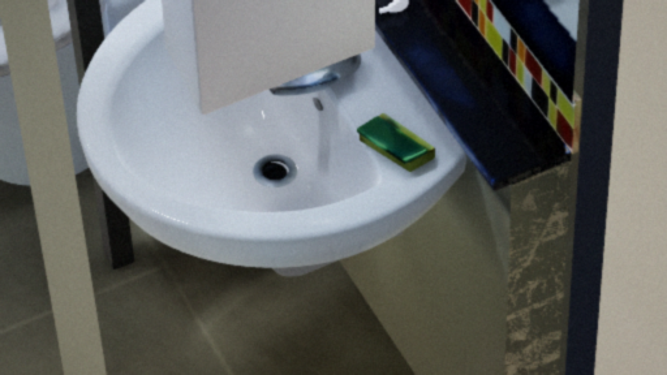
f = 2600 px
How far should the jaws open to grab the sponge?

5 cm

What is the length of the sponge at its widest or tallest, whichever is longer?

11 cm

How far does the sponge lie from the point of view of this shot?

380 cm

